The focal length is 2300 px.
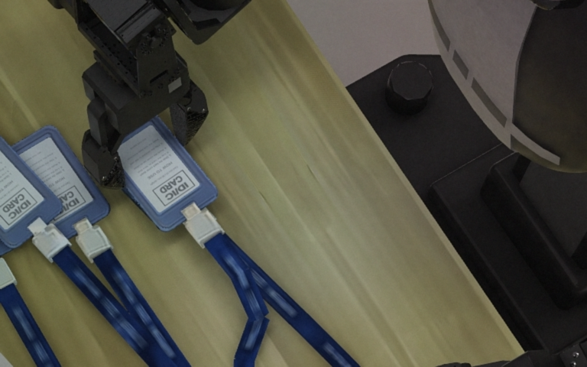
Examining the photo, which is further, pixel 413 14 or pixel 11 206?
pixel 413 14

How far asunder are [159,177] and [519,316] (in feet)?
2.102

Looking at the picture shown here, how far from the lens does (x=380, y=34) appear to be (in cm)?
313.7

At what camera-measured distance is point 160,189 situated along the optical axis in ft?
7.172

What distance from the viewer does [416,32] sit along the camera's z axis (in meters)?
3.143

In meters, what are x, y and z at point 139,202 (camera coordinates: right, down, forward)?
(-0.146, 0.018, 2.179)

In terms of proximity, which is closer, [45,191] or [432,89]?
[45,191]

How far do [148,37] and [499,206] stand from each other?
0.830m

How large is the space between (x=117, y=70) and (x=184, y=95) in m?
0.118

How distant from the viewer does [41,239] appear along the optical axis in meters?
2.198

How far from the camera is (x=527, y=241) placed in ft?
8.711

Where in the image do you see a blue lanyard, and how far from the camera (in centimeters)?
(126, 296), 219.5 centimeters

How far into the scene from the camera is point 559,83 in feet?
5.769

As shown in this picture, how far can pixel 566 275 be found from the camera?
102.76 inches

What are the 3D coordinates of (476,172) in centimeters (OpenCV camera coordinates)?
(21.7, -1.3, 272.8)

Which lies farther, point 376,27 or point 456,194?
point 376,27

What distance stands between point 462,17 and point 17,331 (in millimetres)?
584

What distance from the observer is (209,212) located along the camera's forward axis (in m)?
2.177
